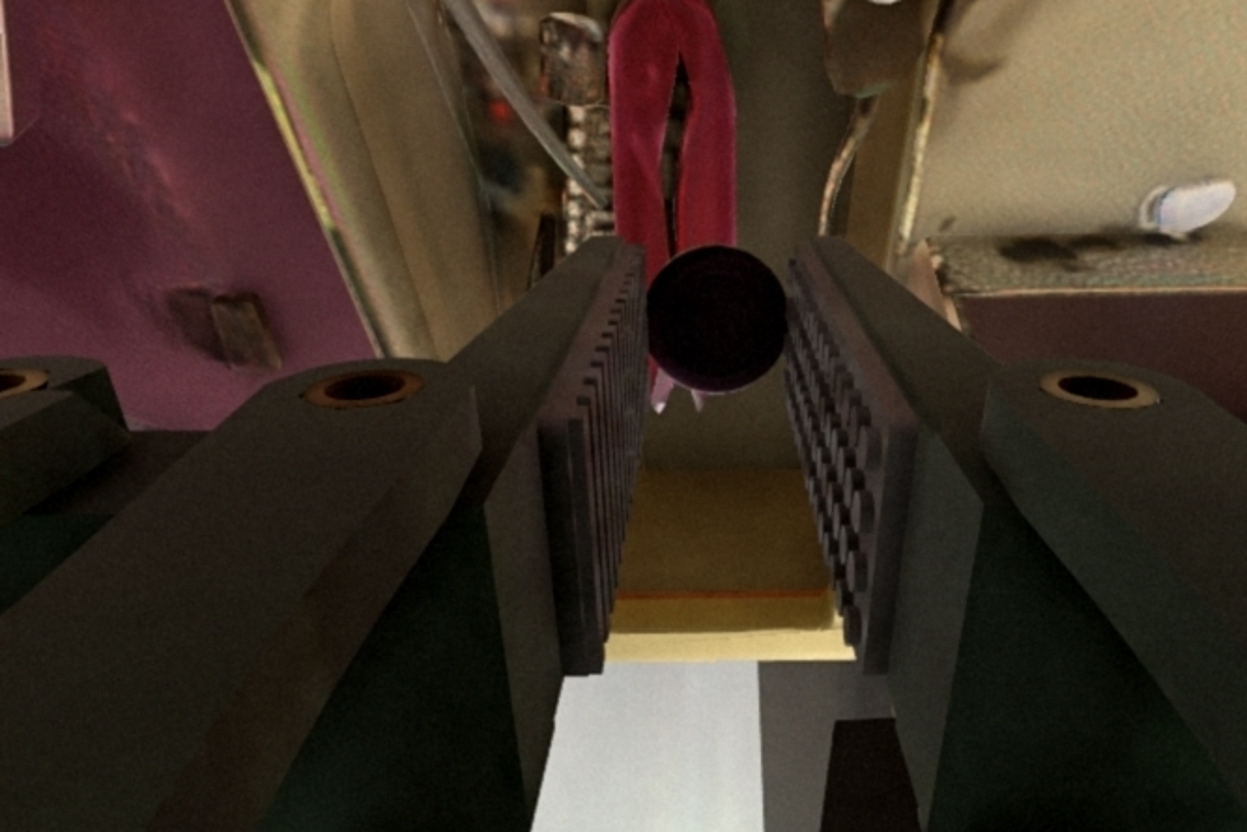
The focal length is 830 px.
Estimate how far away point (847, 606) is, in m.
0.066
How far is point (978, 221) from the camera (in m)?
0.147
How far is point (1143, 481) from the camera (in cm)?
3.4
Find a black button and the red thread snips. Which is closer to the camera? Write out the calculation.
Black button: pixel (709, 335), depth ≈ 11.9 cm
Red thread snips: pixel (707, 180), depth ≈ 18.4 cm
Compare the depths: 11.9 < 18.4
Answer: black button
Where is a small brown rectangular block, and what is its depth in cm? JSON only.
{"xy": [243, 335], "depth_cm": 26.4}
